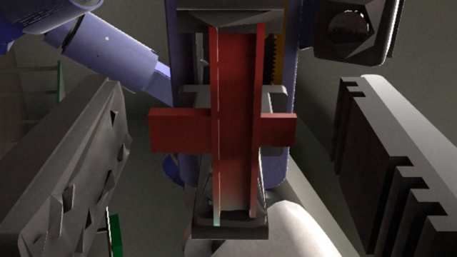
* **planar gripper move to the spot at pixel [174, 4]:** Left: 2.0 cm, up: 0.4 cm.
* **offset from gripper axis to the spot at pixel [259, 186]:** Right: 0.6 cm, down: 2.1 cm.
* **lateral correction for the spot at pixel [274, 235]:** Right.
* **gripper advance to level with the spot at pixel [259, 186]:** 0.6 cm.
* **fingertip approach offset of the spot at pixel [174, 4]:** 7.3 cm.
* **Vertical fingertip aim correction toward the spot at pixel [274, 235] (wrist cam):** Down.
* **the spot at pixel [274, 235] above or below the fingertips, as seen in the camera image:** Below.
